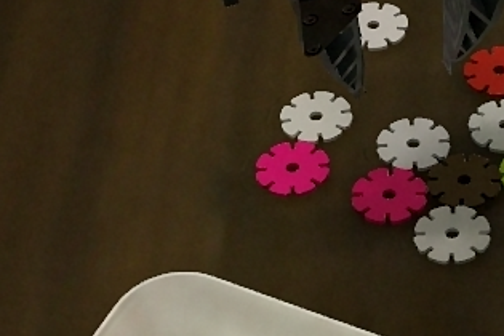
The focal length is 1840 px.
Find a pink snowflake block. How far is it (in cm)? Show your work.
Pixel: (416, 191)
Edges: (363, 196), (424, 196)
Span in the image = 424 - 363 = 61 px
True span ~ 2.6 cm
Depth = focal length * true span / span in the image = 1840 * 2.6 / 61 = 78.4 cm
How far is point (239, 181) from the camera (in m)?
0.794
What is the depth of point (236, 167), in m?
0.800
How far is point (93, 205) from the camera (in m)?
0.788
